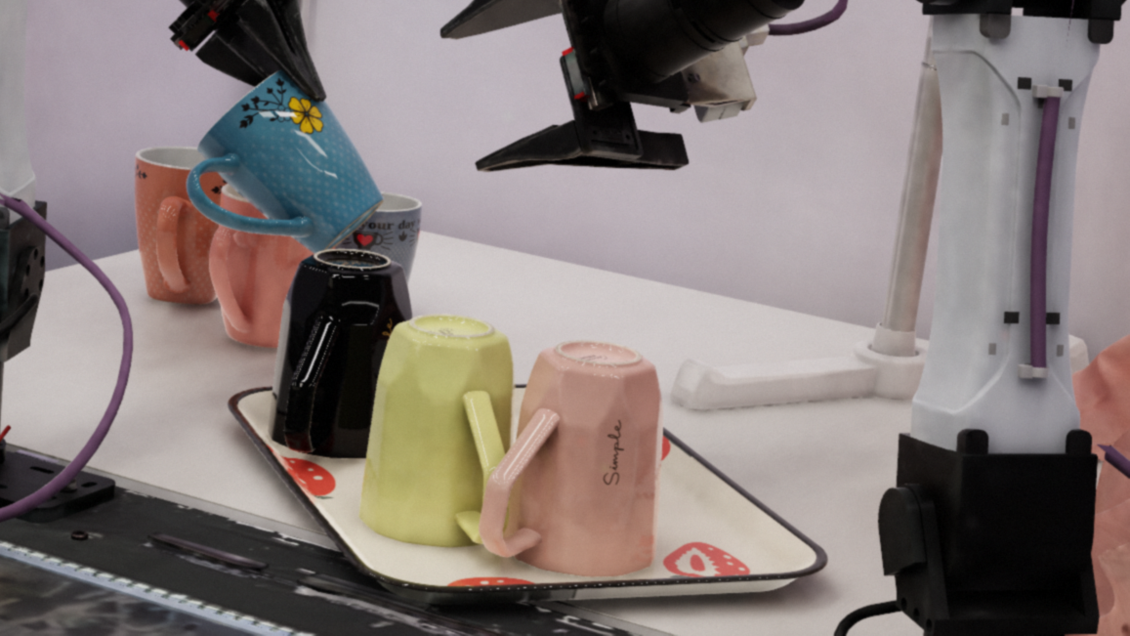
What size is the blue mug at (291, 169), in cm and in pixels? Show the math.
Physical span ≈ 10.0 cm
Edge pixels: (232, 229), (339, 122)
Span in pixels = √((339 − 232)² + (229 − 122)²) = 151 px
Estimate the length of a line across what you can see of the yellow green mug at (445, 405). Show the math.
Physical span ≈ 12.9 cm
Edge pixels: (425, 545), (459, 315)
Span in pixels = √((459 − 425)² + (545 − 315)²) = 232 px
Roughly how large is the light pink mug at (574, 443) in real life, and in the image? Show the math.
Physical span ≈ 12.8 cm
Edge pixels: (564, 574), (582, 340)
Span in pixels = √((582 − 564)² + (574 − 340)²) = 235 px
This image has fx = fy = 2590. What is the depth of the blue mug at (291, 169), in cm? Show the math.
Distance = focal length × physical span / span in pixels = 2590 × 10.0 / 151 = 171.5 cm
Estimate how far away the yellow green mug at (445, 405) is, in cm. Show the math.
Distance = focal length × physical span / span in pixels = 2590 × 12.9 / 232 = 144.0 cm
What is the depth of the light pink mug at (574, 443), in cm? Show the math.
Distance = focal length × physical span / span in pixels = 2590 × 12.8 / 235 = 141.1 cm
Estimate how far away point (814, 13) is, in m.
2.026
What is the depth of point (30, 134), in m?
1.975
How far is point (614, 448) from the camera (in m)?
1.367
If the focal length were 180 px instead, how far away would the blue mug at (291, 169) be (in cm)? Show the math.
Distance = focal length × physical span / span in pixels = 180 × 10.0 / 151 = 11.9 cm
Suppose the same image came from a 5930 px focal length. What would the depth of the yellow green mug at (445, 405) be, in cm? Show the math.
Distance = focal length × physical span / span in pixels = 5930 × 12.9 / 232 = 329.7 cm
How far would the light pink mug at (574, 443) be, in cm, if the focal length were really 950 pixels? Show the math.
Distance = focal length × physical span / span in pixels = 950 × 12.8 / 235 = 51.7 cm
